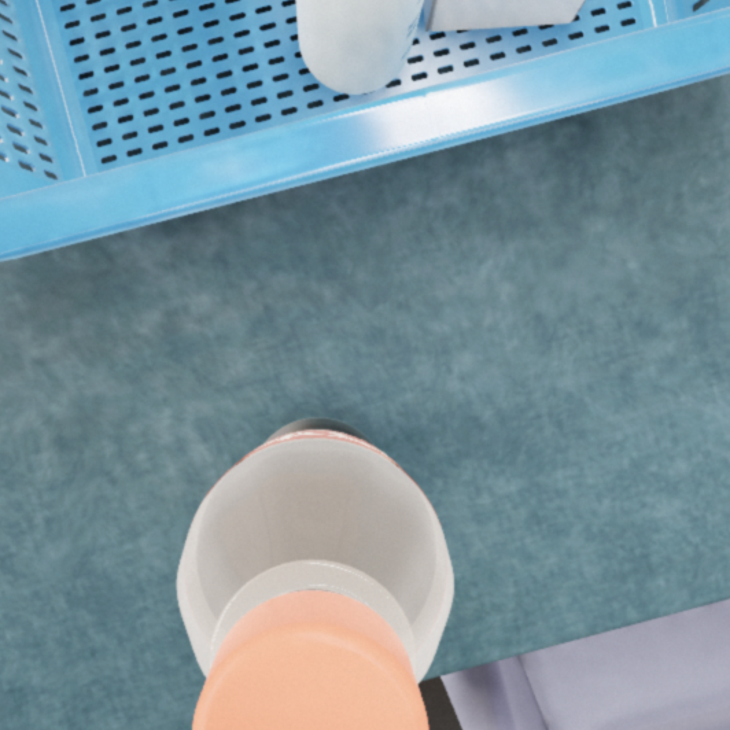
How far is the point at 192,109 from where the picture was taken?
308mm

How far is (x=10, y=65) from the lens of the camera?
280 mm

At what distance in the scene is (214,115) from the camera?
1.014 ft

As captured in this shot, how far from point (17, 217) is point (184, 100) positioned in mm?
131

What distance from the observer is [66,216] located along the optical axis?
0.203 meters

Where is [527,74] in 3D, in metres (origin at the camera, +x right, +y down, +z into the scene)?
(0.048, -0.086, 0.215)

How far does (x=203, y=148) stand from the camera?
0.208 meters

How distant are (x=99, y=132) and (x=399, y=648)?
288 mm

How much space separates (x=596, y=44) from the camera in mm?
217

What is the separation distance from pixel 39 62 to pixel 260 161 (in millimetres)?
161

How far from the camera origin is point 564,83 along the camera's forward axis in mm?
215

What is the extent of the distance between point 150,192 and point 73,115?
133 millimetres

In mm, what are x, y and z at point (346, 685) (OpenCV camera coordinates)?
(-2, 39, 78)

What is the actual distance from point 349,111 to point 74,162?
0.156 meters

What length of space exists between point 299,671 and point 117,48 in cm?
30.7

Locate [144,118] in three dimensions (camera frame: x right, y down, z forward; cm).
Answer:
(-9.9, -10.9, 30.7)

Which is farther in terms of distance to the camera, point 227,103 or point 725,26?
point 227,103

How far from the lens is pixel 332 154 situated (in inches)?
8.25

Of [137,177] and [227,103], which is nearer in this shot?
[137,177]

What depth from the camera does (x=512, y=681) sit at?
57.6cm
